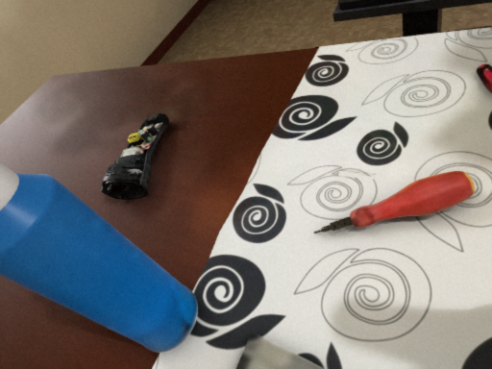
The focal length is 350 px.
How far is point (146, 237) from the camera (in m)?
0.343
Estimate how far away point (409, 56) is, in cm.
36.8
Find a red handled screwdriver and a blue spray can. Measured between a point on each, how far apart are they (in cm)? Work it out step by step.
Red handled screwdriver: at (403, 202), depth: about 24.5 cm
Blue spray can: at (86, 257), depth: about 18.0 cm
Difference in the image plane: about 19.5 cm
Depth difference = 24.5 - 18.0 = 6.5 cm
Straight-line distance = sqrt(difference in the image plane^2 + depth difference^2) = sqrt(19.5^2 + 6.5^2) = 20.6 cm
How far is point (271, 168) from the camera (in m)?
0.340
